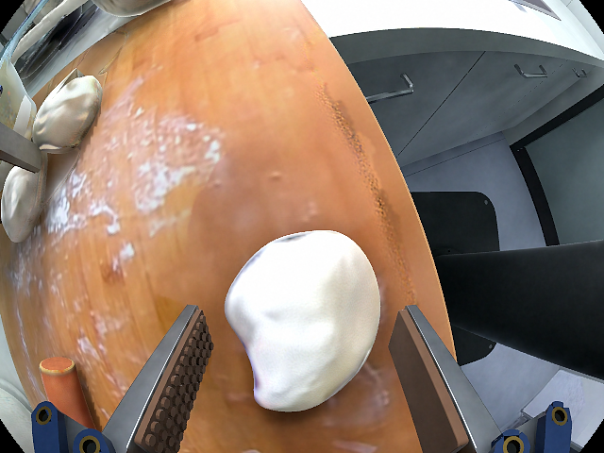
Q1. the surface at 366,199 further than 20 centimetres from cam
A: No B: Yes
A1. A

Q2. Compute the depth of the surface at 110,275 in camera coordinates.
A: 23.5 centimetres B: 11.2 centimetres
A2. B

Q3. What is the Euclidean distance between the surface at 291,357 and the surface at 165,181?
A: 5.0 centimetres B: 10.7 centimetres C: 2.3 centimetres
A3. B

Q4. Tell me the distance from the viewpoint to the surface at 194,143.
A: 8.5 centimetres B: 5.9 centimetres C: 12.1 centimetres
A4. C

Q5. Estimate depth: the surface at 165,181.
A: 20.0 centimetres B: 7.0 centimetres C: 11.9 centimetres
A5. C

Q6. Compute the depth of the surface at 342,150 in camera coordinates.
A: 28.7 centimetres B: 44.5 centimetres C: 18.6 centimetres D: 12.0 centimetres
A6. D

